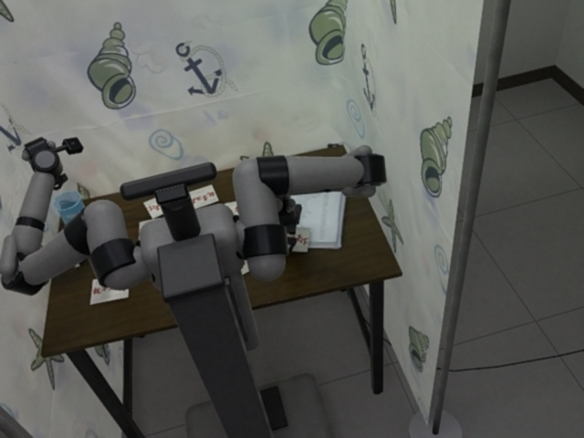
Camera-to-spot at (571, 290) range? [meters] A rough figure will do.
2.3 m

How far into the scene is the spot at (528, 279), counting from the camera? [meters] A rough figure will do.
2.4 m

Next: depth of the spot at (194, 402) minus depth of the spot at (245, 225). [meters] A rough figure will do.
1.0 m

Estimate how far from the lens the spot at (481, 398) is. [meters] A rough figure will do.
2.1 m

